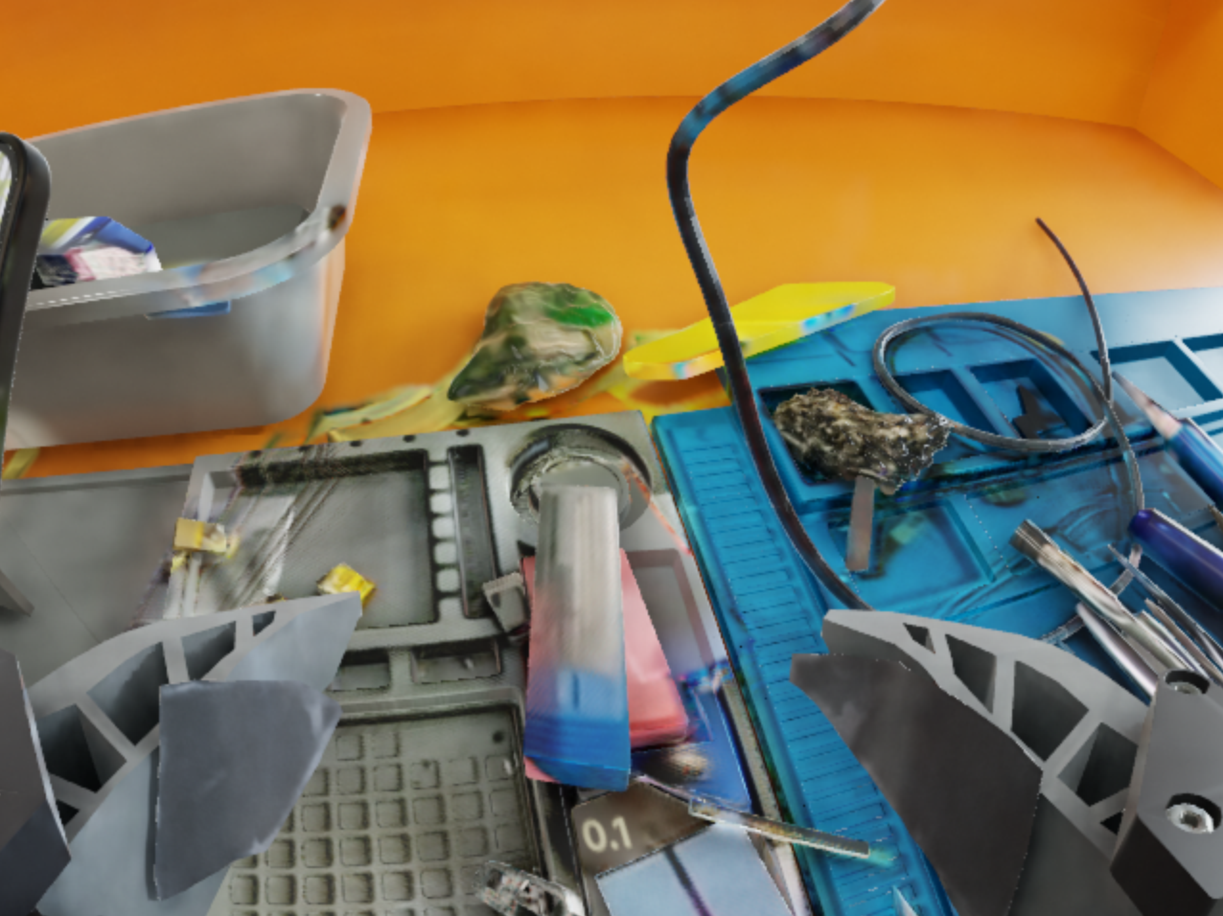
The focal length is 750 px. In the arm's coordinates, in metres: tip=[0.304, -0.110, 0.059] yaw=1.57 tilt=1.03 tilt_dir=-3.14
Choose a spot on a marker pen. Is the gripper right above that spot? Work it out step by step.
Marker pen: pixel (1220, 591)
Spot straight below the gripper: (580, 704)
Offset right in the picture ≈ 0.185 m
Offset up in the picture ≈ 0.021 m
Picture right, in the arm's axes = (cos(yaw), sin(yaw)) = (cos(1.57), sin(1.57)) = (0.001, 1.000)
Picture up, in the arm's axes = (-sin(yaw), cos(yaw)) = (-1.000, 0.001)
Move = offset right × picture right + offset up × picture up = 0.185 × (0.001, 1.000) + 0.021 × (-1.000, 0.001) = (-0.021, 0.185) m
Target = tip + move = (0.304, -0.110) + (-0.021, 0.185) = (0.283, 0.075) m
Length of the move = √((-0.021)² + 0.185²) = 0.186 m
Lined up (within 0.02 m)? 0.186 ≥ 0.02, so no
